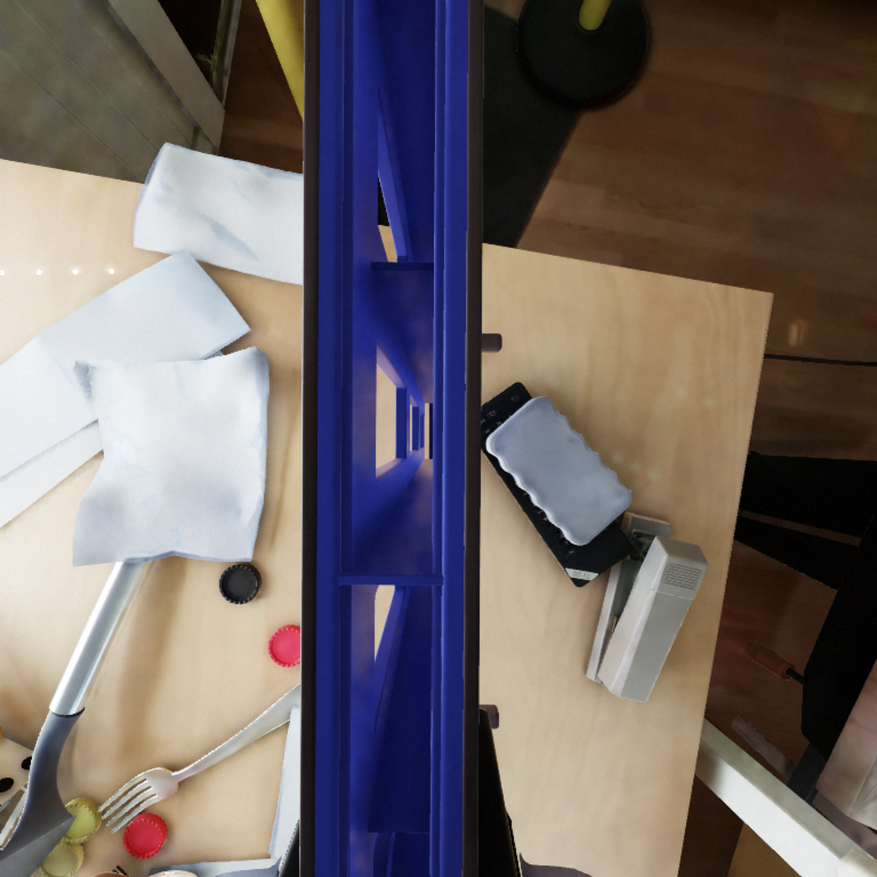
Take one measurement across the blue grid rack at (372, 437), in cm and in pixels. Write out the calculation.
Real size: about 1.7 cm
Edge pixels: (301, 437), (480, 439)
Apparent size = sqrt((480 - 301)^2 + (439 - 437)^2) = 179 px
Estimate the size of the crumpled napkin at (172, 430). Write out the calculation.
Real size: about 15.0 cm
Edge pixels: (167, 557), (175, 362)
Apparent size = sqrt((175 - 167)^2 + (557 - 362)^2) = 195 px
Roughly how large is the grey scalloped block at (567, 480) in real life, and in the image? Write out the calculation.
Real size: about 10.6 cm
Edge pixels: (510, 415), (607, 526)
Apparent size = sqrt((607 - 510)^2 + (526 - 415)^2) = 147 px
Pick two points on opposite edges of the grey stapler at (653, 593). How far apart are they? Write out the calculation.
Real size: about 13.6 cm
Edge pixels: (628, 699), (670, 524)
Apparent size = sqrt((670 - 628)^2 + (699 - 524)^2) = 180 px
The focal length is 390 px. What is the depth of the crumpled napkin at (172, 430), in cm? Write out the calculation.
Depth = focal length * real size / apparent size = 390 * 15.0 / 195 = 30.0 cm
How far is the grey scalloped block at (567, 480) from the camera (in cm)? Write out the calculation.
Depth = focal length * real size / apparent size = 390 * 10.6 / 147 = 28.1 cm
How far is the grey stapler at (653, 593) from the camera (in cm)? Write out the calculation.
Depth = focal length * real size / apparent size = 390 * 13.6 / 180 = 29.5 cm
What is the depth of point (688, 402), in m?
0.329
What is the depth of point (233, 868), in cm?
31.9
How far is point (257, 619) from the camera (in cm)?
32.1
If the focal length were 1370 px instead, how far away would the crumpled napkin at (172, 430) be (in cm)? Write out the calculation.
Depth = focal length * real size / apparent size = 1370 * 15.0 / 195 = 105.4 cm
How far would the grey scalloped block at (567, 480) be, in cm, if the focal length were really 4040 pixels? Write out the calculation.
Depth = focal length * real size / apparent size = 4040 * 10.6 / 147 = 291.3 cm
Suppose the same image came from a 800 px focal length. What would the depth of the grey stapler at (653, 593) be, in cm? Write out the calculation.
Depth = focal length * real size / apparent size = 800 * 13.6 / 180 = 60.4 cm
